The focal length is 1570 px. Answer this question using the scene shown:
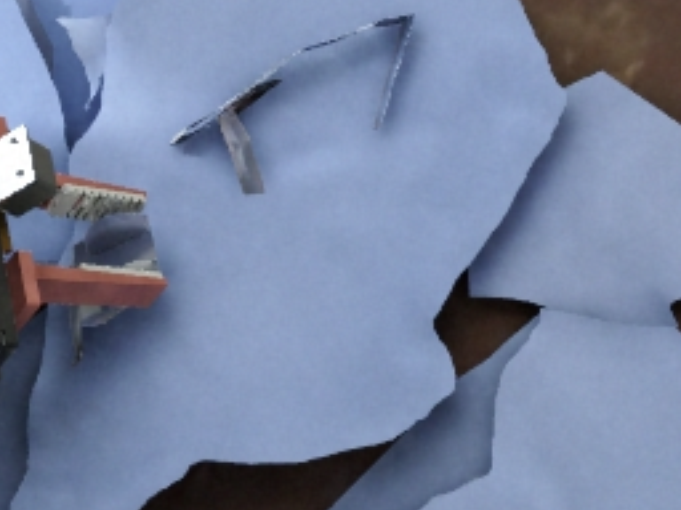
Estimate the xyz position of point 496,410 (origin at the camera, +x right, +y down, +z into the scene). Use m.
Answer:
(0.073, 0.073, 0.733)

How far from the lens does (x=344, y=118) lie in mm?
825

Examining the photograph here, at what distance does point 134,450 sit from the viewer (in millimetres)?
698

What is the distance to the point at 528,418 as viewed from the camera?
2.392 feet

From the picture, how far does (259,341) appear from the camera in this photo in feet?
2.41

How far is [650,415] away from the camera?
733 mm

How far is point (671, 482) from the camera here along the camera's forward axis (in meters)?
0.71

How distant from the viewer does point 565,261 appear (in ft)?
2.52

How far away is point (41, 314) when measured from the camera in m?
0.80

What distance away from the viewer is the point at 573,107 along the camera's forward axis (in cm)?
81.1
